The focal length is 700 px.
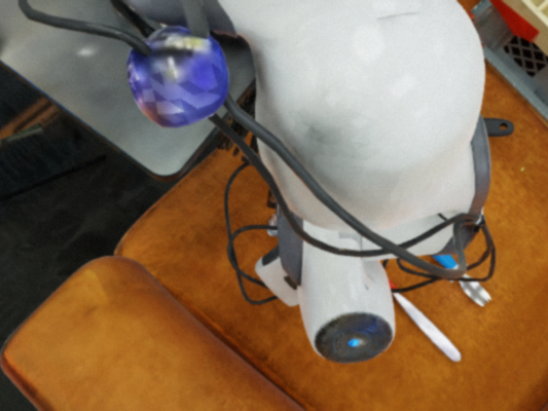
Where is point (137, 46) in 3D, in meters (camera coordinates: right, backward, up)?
(-0.051, -0.260, 0.059)

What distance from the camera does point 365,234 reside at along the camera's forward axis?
0.308 meters

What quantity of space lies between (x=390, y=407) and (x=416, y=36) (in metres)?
0.704

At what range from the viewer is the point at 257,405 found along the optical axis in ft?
2.620

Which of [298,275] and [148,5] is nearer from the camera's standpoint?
[148,5]

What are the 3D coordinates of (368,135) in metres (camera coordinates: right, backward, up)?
(0.037, -0.271, 0.027)

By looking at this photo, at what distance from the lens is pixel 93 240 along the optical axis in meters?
1.350

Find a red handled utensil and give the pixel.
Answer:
(434,331)

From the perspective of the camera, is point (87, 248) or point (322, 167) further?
point (87, 248)

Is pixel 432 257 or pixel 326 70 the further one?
pixel 432 257

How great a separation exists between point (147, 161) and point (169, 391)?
25.9 cm

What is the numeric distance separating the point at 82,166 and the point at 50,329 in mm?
689

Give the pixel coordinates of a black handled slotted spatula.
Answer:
(496, 132)

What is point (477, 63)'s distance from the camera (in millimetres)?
280

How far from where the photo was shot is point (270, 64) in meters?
0.286

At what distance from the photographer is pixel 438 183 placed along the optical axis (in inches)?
12.72

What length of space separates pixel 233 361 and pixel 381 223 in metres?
0.544

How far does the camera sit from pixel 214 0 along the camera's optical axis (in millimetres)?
257

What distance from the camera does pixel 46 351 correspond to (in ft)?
2.392
